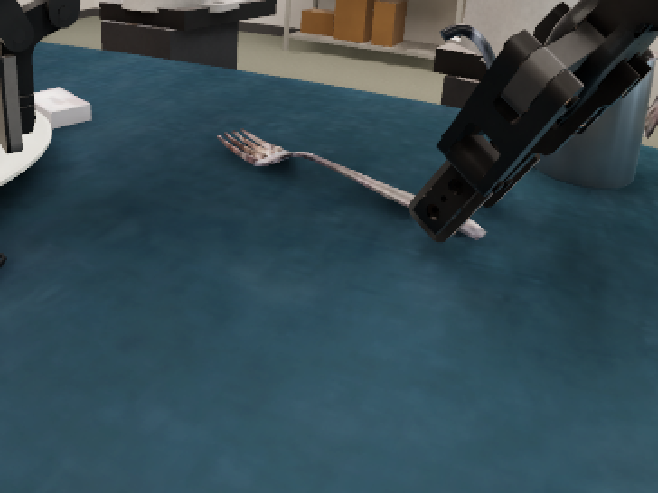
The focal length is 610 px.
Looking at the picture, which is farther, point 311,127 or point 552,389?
point 311,127

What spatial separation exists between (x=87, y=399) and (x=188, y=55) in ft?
2.190

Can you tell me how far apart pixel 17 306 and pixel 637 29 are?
0.755 feet

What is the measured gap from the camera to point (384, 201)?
29.8 cm

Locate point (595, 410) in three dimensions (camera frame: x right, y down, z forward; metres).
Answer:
(0.080, 0.052, 0.170)

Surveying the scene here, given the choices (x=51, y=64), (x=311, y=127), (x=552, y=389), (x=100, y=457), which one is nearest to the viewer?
(x=100, y=457)

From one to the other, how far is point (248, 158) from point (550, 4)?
1.122 ft

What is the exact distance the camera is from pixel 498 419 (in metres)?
0.168

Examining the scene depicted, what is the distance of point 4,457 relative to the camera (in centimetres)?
14.3

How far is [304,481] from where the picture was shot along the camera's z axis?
5.82 inches

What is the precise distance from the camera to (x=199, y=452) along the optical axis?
154 mm

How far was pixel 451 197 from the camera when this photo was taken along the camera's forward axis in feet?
0.753

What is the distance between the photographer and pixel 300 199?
0.295m

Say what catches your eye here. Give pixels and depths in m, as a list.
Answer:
- silver fork (272, 158): 0.332 m

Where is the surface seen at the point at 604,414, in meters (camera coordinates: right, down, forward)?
(0.082, 0.053, 0.168)

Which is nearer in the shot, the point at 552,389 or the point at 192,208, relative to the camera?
the point at 552,389

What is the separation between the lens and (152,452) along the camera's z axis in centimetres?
15.2

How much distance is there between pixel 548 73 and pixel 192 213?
0.174 m
